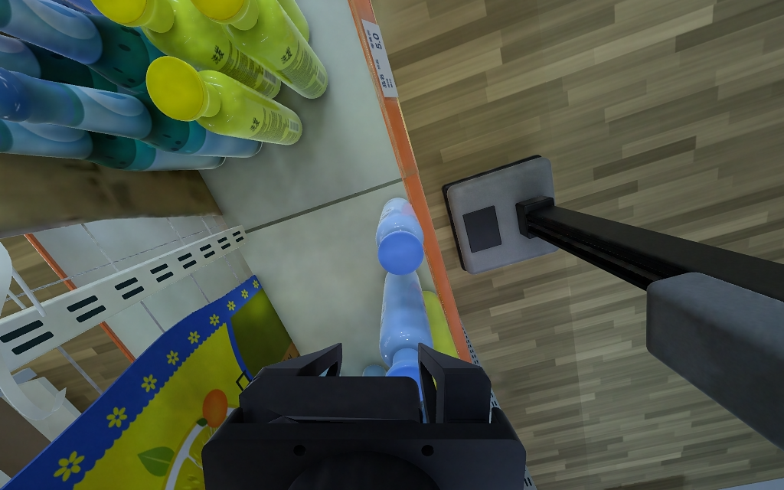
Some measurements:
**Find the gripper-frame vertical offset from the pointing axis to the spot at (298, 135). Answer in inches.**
8.3 inches up

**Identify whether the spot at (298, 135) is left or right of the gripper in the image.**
left

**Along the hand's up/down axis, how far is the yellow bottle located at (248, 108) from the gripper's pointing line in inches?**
7.7 inches up

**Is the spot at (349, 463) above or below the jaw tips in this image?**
below

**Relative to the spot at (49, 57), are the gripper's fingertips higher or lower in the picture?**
lower

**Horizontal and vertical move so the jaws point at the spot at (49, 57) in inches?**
10.7 inches to the left, 9.0 inches up

